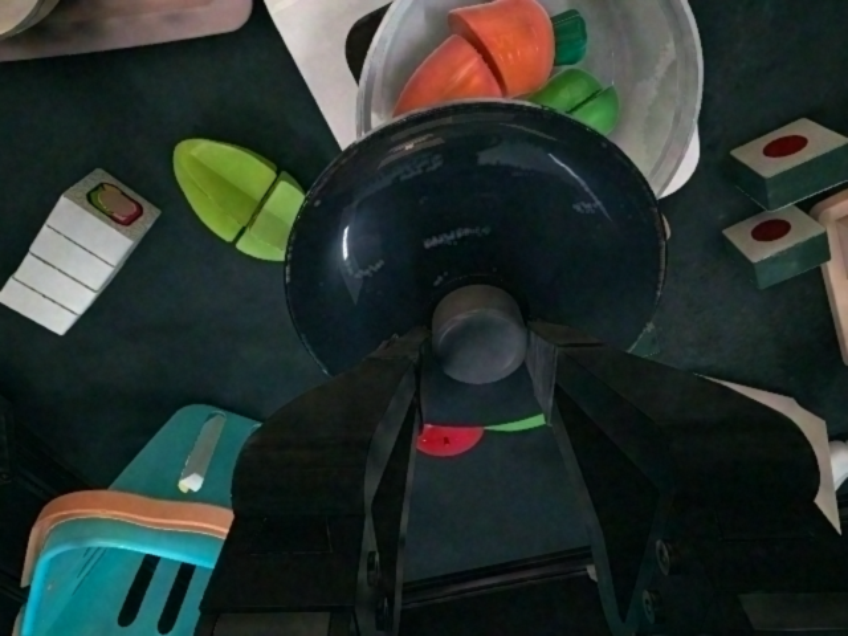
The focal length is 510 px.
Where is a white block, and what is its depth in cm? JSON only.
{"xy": [115, 220], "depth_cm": 26.0}
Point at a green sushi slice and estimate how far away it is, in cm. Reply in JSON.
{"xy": [770, 160], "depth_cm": 24.8}
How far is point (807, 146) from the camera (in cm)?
24.3
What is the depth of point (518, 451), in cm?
42.1
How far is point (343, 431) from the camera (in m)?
0.08
